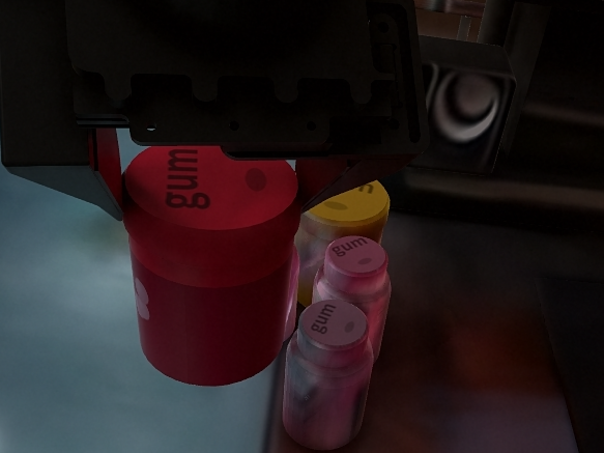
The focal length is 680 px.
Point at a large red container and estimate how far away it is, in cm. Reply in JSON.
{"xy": [241, 316], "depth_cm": 26.1}
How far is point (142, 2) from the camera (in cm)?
15.9
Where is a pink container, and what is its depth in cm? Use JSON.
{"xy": [321, 396], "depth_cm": 36.3}
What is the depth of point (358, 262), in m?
0.40
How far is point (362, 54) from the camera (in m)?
0.18
